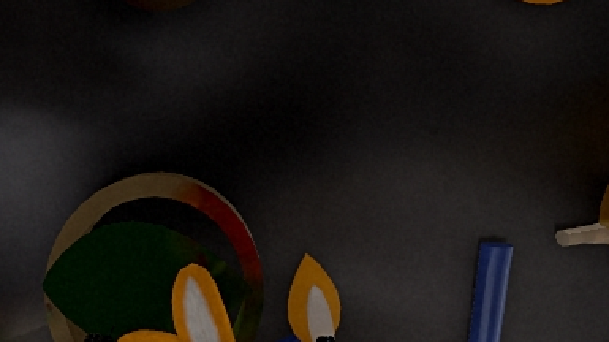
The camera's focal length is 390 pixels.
**Question:** Report the depth value at pixel x=138, y=341.
**Answer:** 4.9 inches

**Question:** Find the distance between the tape roll near x=146, y=181 and the camera.
**Answer:** 4.9 inches

**Question:** camera to pixel x=128, y=326 distance pls
**Answer:** 5.0 inches

**Question:** Pixel x=222, y=269 is less than 9 inches from camera, true? Write 1 for yes and 0 for no.
**Answer:** 1

